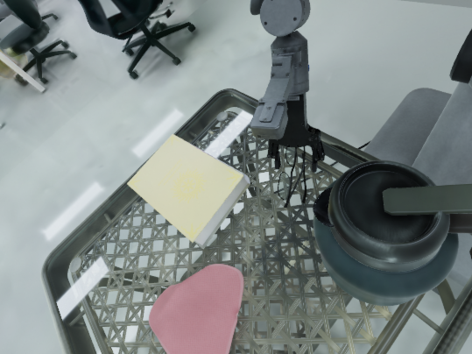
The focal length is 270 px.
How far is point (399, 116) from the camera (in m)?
0.936
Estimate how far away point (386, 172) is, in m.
0.268
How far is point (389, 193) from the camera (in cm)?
24.6
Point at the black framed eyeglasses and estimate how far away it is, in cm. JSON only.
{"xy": [292, 151], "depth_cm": 53.8}
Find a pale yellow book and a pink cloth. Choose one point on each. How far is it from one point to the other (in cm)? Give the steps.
Pale yellow book: at (173, 181), depth ~ 56.2 cm
Pink cloth: at (212, 293), depth ~ 43.5 cm
Offset in the image plane ~ 18.7 cm
Depth offset = 56.2 - 43.5 = 12.7 cm
Distance = sqrt(offset in the image plane**2 + depth offset**2) = sqrt(18.7**2 + 12.7**2) = 22.6 cm
